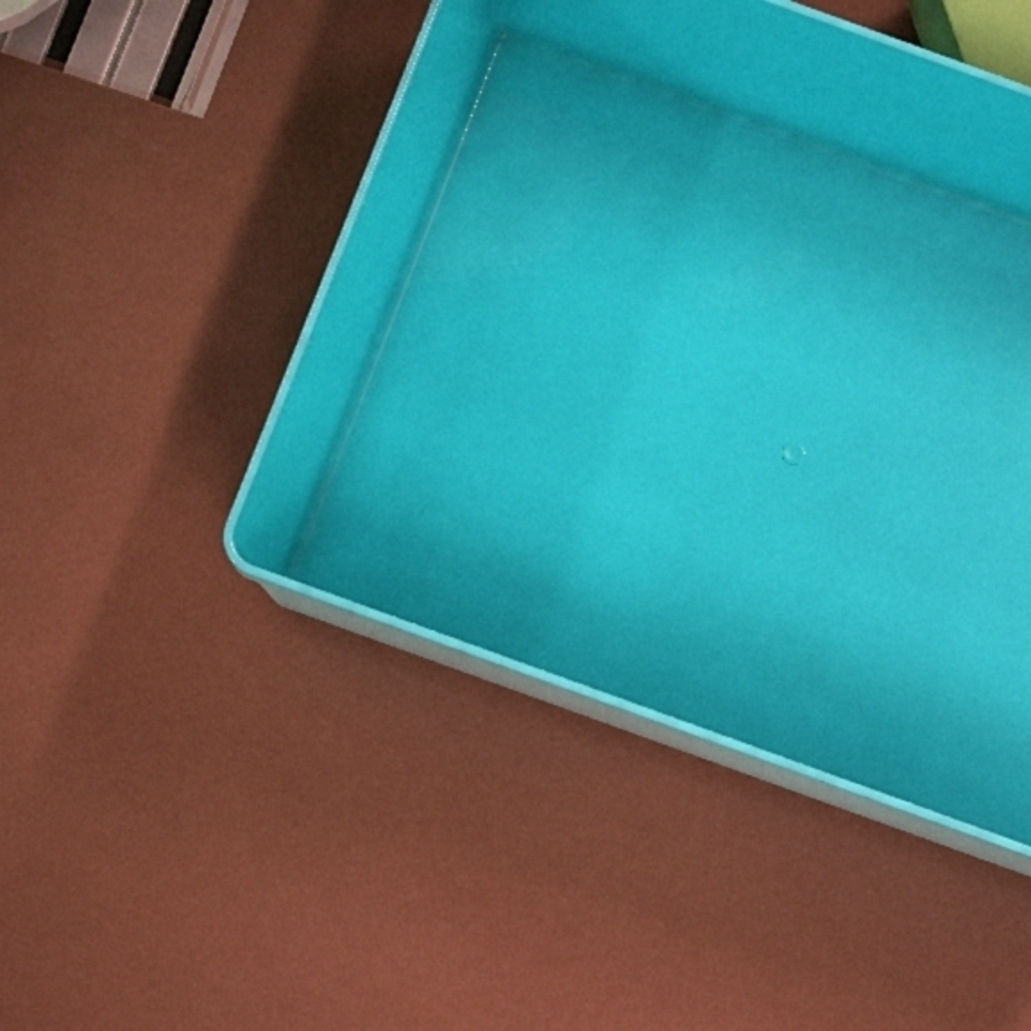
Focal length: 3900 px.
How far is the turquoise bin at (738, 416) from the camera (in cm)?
131.9
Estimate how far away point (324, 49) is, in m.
1.38
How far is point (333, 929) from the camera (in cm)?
132.1
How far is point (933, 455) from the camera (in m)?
1.37
